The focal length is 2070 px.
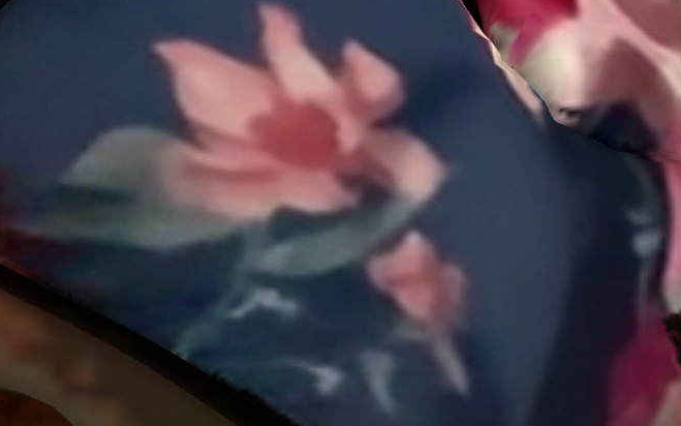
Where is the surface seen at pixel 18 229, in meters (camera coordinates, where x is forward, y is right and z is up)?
(0.490, -0.076, -0.004)

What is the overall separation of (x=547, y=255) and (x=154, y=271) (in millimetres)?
93

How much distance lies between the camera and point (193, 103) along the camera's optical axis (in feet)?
1.62

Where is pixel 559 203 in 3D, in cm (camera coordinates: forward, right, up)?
(49.8, 5.3, 0.2)

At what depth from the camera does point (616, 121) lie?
0.51m

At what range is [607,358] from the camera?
19.01 inches

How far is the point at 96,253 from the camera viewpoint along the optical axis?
1.600 feet

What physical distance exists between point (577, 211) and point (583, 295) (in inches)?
0.85

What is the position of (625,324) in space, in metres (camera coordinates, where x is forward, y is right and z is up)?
(0.486, 0.067, -0.026)

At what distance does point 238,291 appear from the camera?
0.49m

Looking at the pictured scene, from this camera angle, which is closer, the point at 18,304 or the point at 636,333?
the point at 636,333

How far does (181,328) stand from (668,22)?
5.54 inches

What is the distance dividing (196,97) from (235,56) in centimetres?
1.4

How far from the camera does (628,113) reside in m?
0.51

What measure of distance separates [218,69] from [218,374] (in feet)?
0.24

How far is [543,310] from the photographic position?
1.597 ft

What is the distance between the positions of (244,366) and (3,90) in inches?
3.41

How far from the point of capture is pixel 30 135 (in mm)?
487

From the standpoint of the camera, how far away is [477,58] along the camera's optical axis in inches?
20.13
